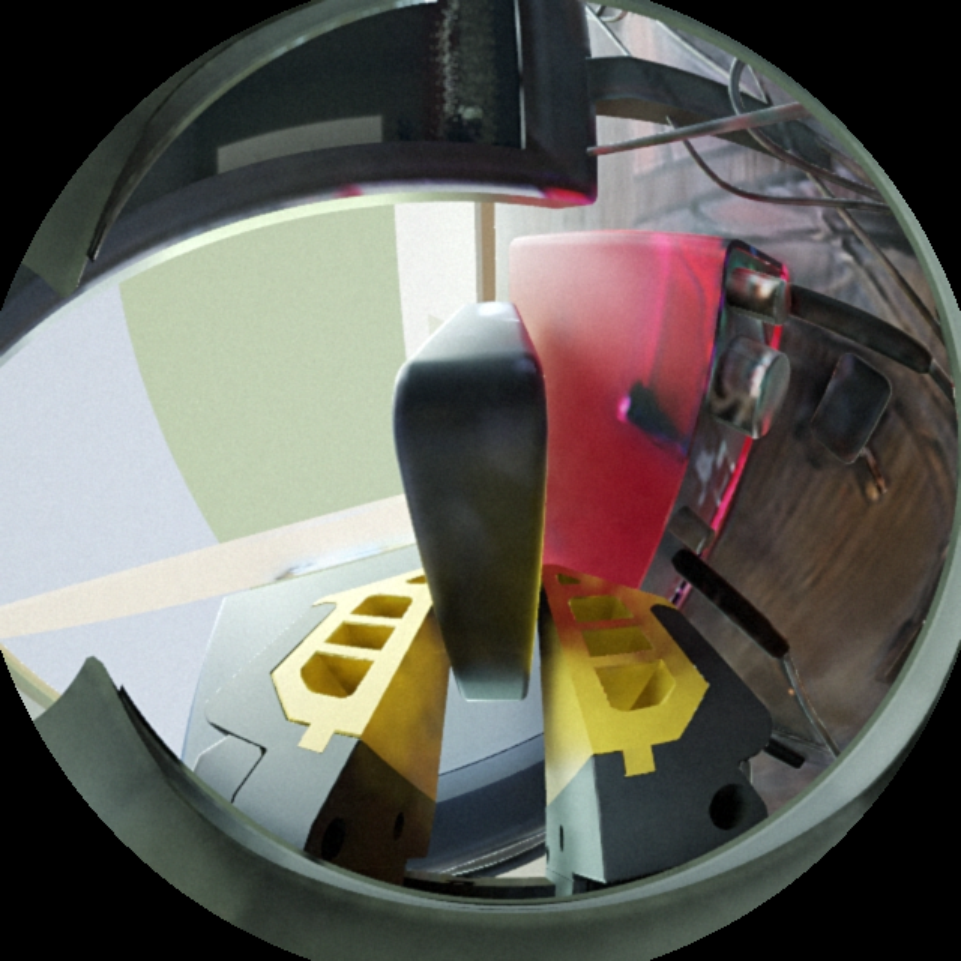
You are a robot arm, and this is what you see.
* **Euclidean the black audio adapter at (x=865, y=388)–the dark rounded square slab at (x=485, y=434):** 0.096 m
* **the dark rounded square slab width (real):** 0.020 m
